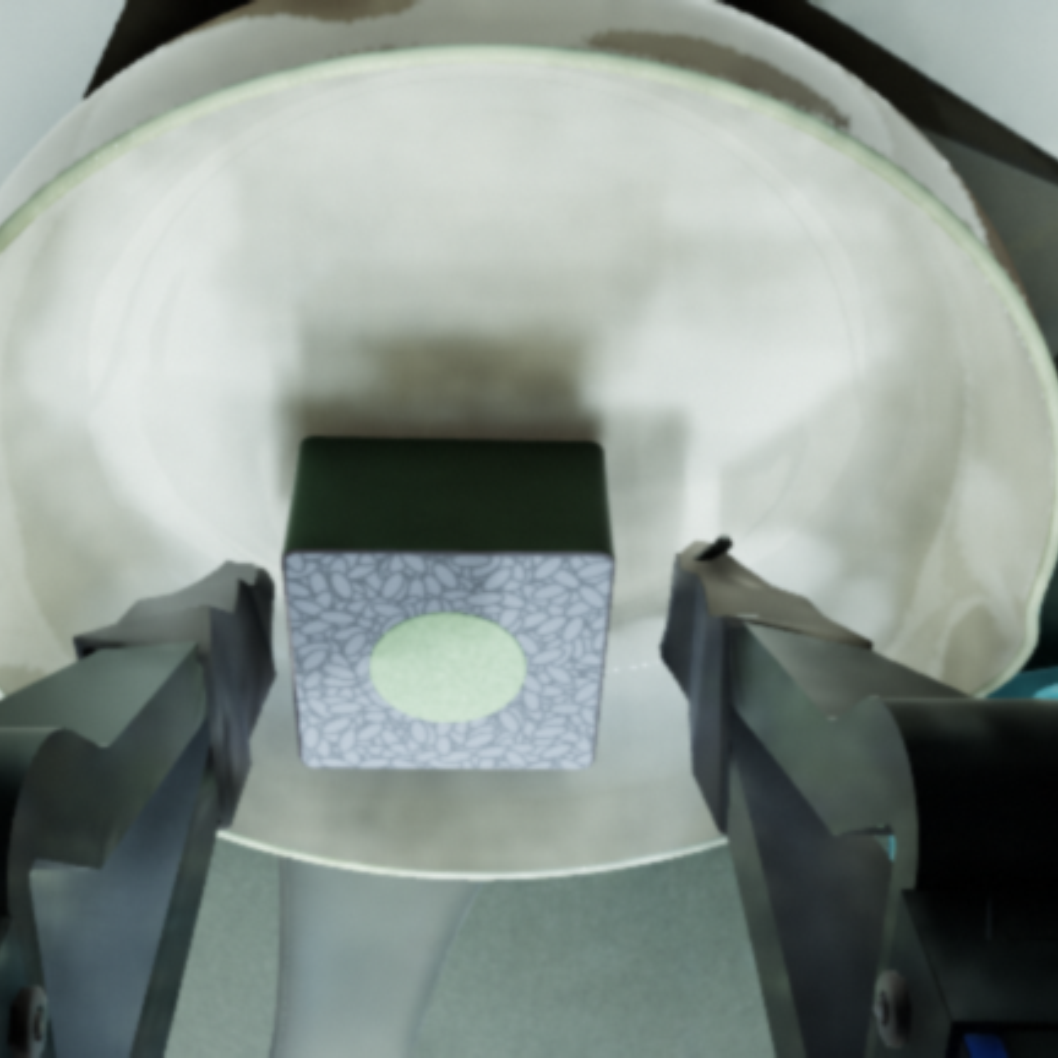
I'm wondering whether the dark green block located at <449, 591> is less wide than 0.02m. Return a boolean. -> False
